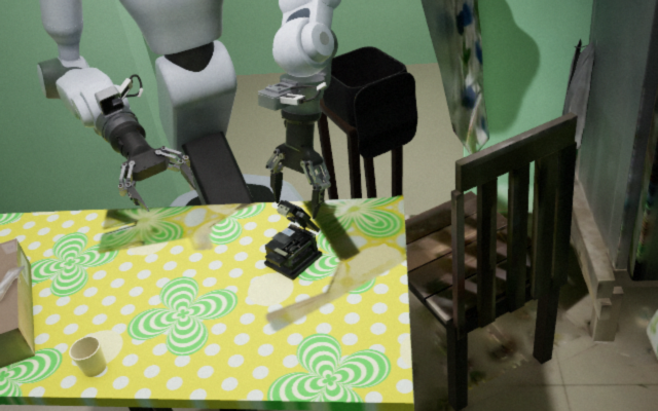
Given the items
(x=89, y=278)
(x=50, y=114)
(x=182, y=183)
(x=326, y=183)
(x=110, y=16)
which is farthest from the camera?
(x=182, y=183)

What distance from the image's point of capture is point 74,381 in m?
1.110

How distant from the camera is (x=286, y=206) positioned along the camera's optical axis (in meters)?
1.216

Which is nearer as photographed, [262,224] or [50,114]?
[262,224]

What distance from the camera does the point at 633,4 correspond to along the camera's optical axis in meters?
1.442

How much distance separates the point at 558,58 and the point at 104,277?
1417 millimetres

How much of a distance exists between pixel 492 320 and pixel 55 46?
1570 millimetres

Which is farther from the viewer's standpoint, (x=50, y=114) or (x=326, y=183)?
(x=50, y=114)

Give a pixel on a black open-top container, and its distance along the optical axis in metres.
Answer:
(367, 106), 1.585 metres

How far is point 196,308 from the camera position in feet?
3.966

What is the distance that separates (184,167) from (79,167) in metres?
1.370

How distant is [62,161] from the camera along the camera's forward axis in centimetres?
242.2

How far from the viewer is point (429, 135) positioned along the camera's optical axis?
2.799m

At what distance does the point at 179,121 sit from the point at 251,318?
73.1 centimetres

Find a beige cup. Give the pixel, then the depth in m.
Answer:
(97, 363), 1.099 m

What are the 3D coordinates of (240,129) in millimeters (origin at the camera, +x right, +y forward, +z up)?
(-399, 3024, 339)

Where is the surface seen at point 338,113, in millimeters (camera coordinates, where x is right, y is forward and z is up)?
(24, 1665, 227)

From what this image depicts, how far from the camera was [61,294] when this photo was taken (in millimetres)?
1284

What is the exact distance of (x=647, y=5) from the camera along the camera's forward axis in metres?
1.363

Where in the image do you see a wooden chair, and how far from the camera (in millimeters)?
(508, 271), 1546 millimeters
